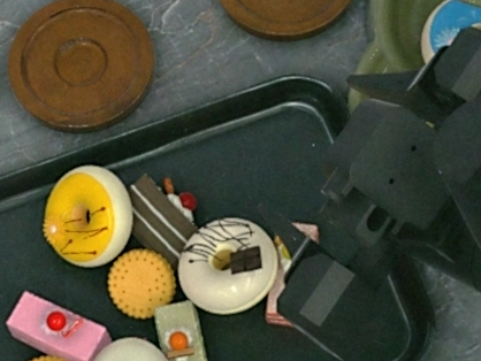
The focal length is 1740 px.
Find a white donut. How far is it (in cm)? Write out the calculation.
Pixel: (234, 246)
Opposite edges: (192, 302), (263, 231)
Size in the image = √((263 − 192)² + (302 − 231)²) = 100 px
True size ≈ 6.8 cm
Distance = focal length × true size / size in the image = 1740 × 6.8 / 100 = 118.3 cm
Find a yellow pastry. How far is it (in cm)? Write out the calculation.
Pixel: (98, 191)
Opposite edges: (73, 263), (105, 169)
Size in the image = √((105 − 73)² + (263 − 169)²) = 99 px
True size ≈ 7.0 cm
Distance = focal length × true size / size in the image = 1740 × 7.0 / 99 = 123.0 cm
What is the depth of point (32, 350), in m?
1.225
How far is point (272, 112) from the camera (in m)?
1.268
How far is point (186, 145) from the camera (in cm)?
126.8
